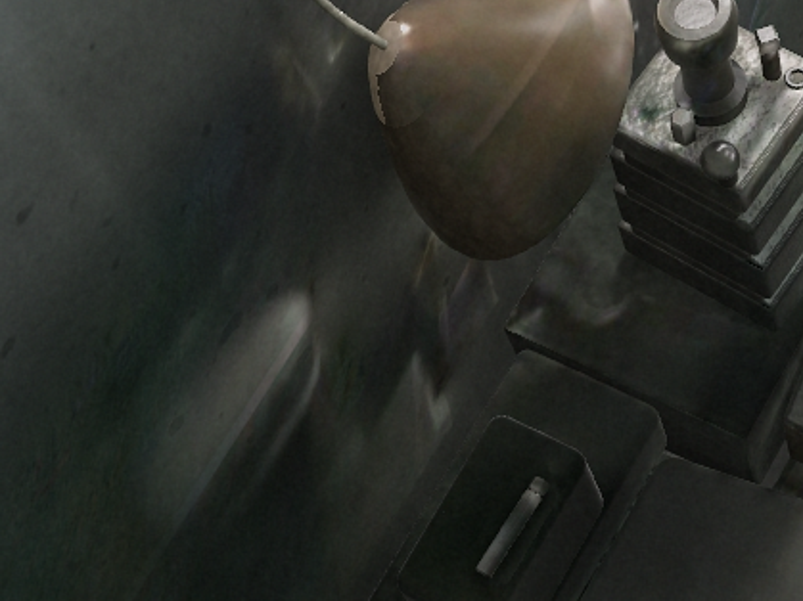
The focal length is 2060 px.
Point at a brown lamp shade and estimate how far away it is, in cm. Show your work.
Location: (504, 121)
Edges: (391, 160), (633, 39)
Span in the image = sqrt((633 - 391)^2 + (160 - 39)^2) = 271 px
True span: about 12.4 cm
Depth = focal length * true span / span in the image = 2060 * 12.4 / 271 = 94.3 cm
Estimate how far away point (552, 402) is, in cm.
106.0
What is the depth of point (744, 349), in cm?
104.8
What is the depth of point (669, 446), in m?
1.101
